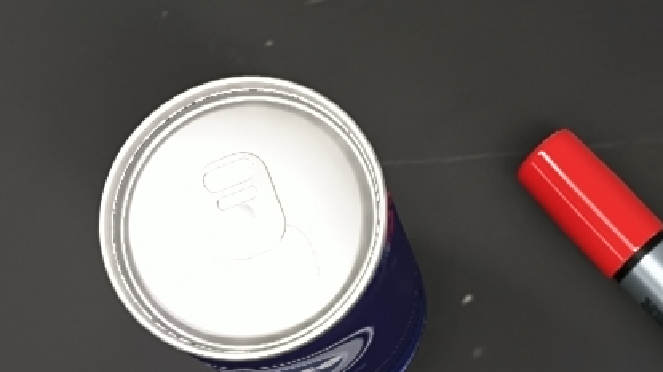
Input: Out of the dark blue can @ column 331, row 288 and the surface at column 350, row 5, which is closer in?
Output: The dark blue can @ column 331, row 288
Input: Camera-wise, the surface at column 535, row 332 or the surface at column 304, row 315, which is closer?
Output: The surface at column 304, row 315
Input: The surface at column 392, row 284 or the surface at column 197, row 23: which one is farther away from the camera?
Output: The surface at column 197, row 23
